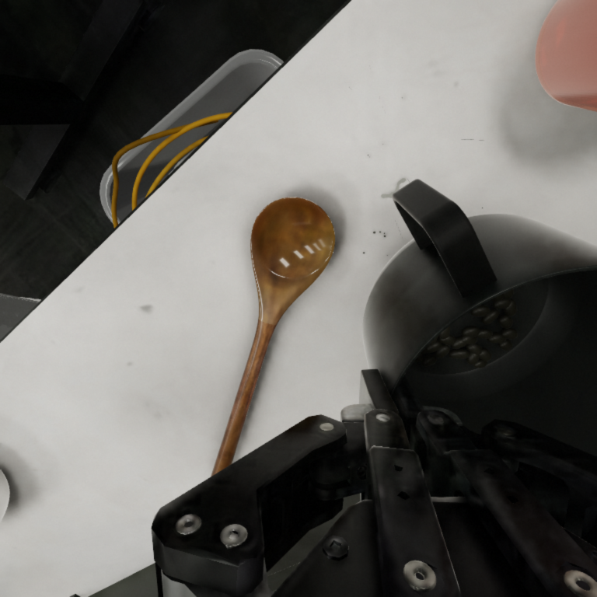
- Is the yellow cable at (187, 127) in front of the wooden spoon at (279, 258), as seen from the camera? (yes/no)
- No
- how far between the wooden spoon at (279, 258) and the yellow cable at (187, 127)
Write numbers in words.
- Two hundred fifty-two millimetres
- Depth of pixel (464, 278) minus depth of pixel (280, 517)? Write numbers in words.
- Twenty-nine millimetres
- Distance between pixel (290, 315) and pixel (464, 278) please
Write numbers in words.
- One hundred forty-seven millimetres
